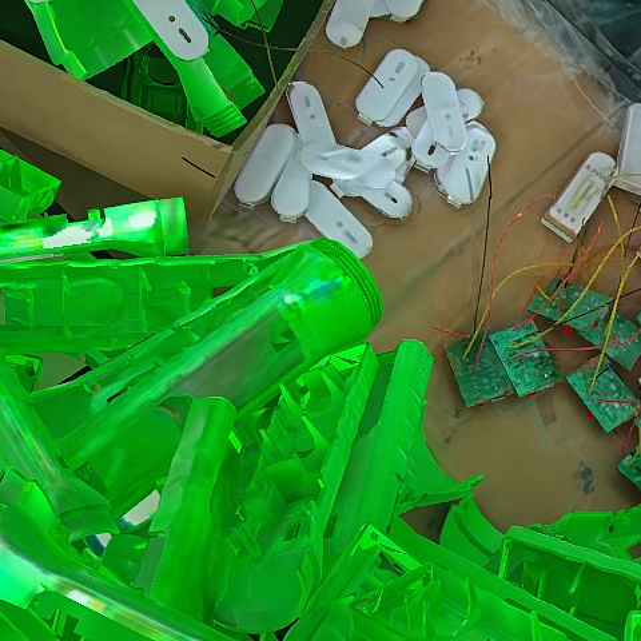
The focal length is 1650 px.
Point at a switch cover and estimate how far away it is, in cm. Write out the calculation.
Pixel: (353, 235)
Endpoints: (310, 196), (366, 254)
Span in pixels = sqrt((366 - 310)**2 + (254 - 196)**2) = 81 px
Real span ~ 4.1 cm
Depth = focal length * real span / span in pixels = 1650 * 4.1 / 81 = 83.5 cm
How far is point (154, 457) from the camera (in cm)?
71.2
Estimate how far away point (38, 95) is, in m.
0.760
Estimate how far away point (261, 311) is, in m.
0.739
